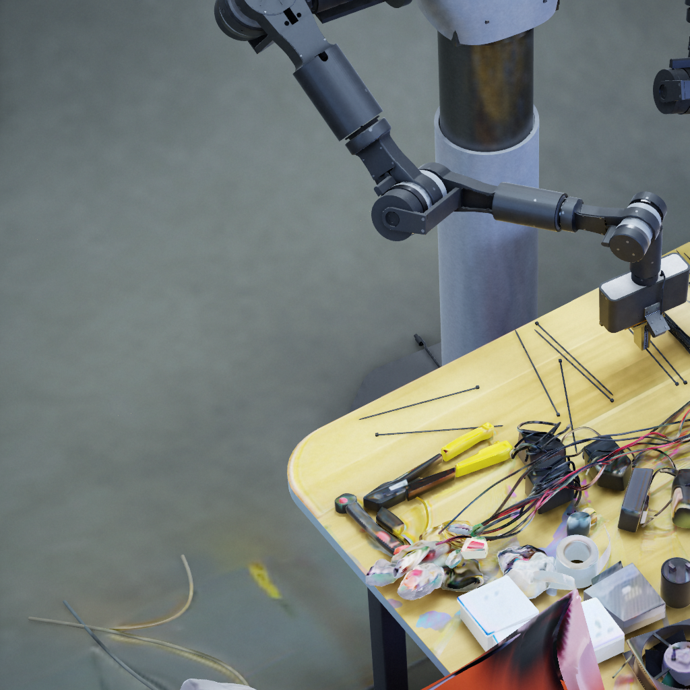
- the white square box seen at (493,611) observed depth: 3.7 m
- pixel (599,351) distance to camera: 4.1 m
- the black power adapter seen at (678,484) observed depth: 3.9 m
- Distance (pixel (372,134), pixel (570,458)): 0.6 m
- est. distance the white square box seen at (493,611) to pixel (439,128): 1.0 m
